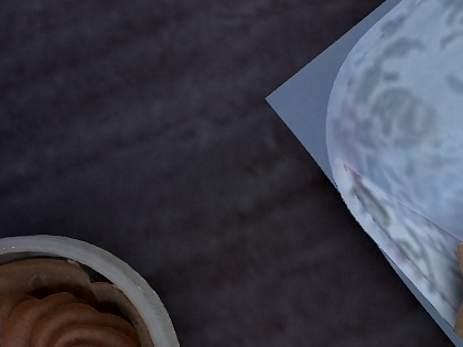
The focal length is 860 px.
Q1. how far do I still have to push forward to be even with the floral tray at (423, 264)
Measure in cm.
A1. 9 centimetres

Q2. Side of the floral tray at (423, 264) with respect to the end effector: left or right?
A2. right

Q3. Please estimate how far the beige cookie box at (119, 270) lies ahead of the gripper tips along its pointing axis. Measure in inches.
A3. 2 inches

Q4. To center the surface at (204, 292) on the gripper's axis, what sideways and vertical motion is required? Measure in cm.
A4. left 1 centimetre / down 5 centimetres

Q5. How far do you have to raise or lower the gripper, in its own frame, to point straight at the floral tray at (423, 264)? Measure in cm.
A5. down 4 centimetres

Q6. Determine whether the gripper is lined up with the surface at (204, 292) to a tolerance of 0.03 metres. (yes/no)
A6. no

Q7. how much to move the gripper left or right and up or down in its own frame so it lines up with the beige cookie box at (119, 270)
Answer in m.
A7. left 0.02 metres / down 0.02 metres

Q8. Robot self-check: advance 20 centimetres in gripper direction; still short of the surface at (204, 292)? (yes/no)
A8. no

